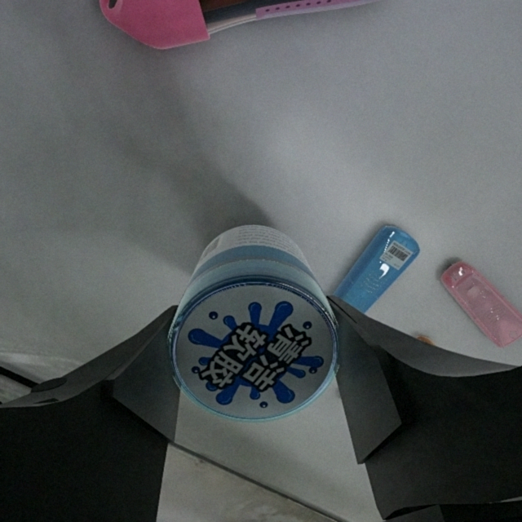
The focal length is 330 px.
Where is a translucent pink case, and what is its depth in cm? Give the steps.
Position in the image: (504, 313)
Opposite edges: (472, 319), (499, 292)
Apparent span = sqrt((499 - 472)^2 + (319 - 292)^2) = 38 px
Actual span ≈ 2.6 cm
Depth = focal length * actual span / apparent span = 330 * 2.6 / 38 = 22.6 cm
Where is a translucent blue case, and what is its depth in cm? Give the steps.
Position in the image: (379, 272)
Opposite edges: (360, 256), (394, 282)
Apparent span = sqrt((394 - 360)^2 + (282 - 256)^2) = 43 px
Actual span ≈ 2.8 cm
Depth = focal length * actual span / apparent span = 330 * 2.8 / 43 = 21.5 cm
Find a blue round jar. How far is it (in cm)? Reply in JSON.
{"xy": [217, 250], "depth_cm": 14.9}
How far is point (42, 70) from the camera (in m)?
0.172
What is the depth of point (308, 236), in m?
0.219
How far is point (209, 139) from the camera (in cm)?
19.1
